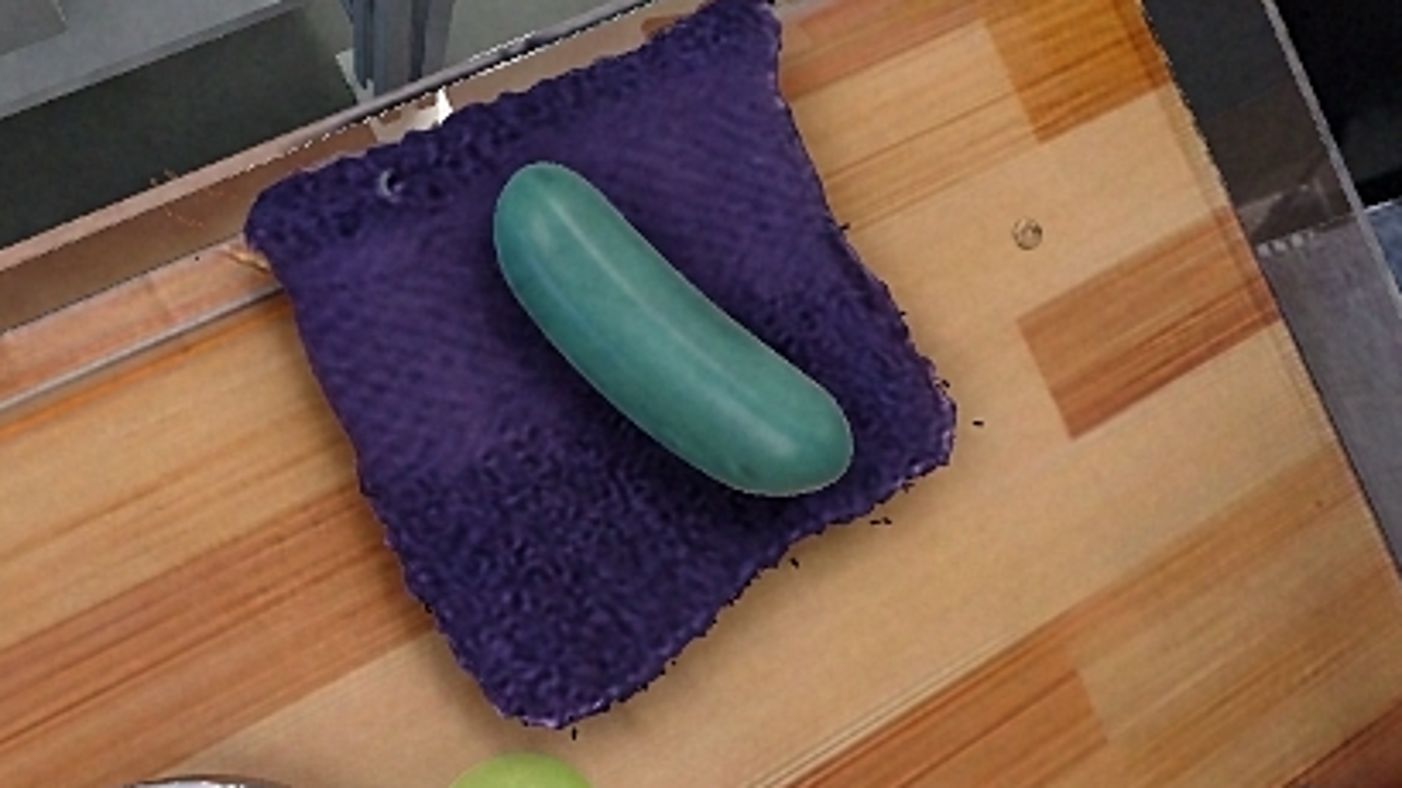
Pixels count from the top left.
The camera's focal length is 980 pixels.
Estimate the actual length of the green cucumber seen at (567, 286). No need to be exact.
7 centimetres
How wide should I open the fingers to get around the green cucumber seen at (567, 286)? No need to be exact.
2 centimetres
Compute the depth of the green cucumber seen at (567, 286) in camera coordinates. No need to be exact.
15 centimetres
